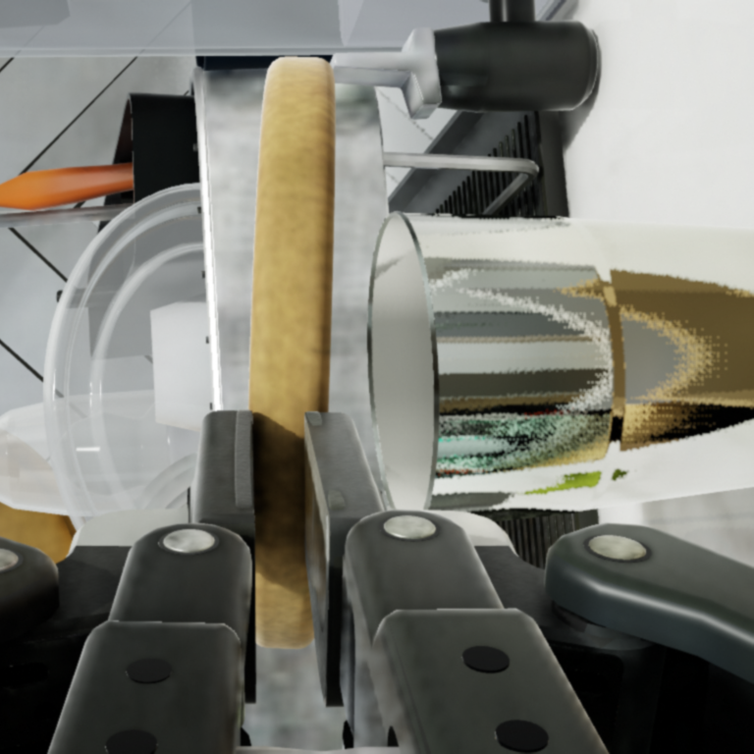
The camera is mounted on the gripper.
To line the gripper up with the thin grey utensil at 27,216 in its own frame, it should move 10.3 cm to the left and 2.2 cm down.
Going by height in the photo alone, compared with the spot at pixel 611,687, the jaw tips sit higher.
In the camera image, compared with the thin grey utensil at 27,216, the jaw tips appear lower.
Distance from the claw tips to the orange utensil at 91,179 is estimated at 36.1 cm.
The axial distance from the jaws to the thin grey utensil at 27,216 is 37.1 cm.
